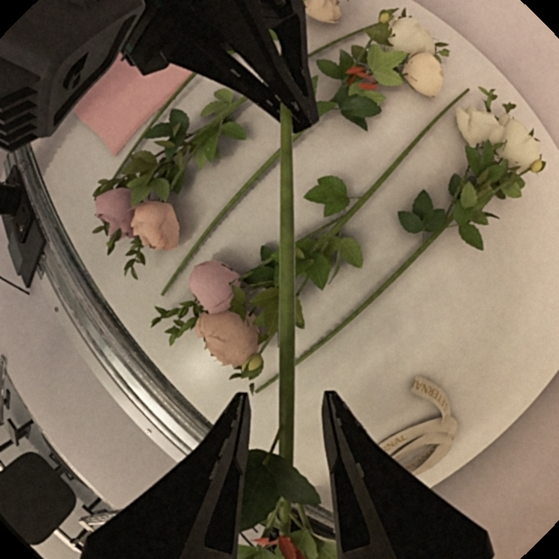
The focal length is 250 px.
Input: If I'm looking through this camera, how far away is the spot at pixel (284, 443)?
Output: 0.09 m
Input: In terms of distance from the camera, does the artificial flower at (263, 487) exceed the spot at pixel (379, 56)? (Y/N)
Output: N
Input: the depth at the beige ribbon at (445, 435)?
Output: 0.26 m
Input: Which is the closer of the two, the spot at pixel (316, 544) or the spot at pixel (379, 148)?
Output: the spot at pixel (316, 544)
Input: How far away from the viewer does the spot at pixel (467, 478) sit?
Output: 0.27 m
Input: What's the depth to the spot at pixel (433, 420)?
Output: 0.26 m
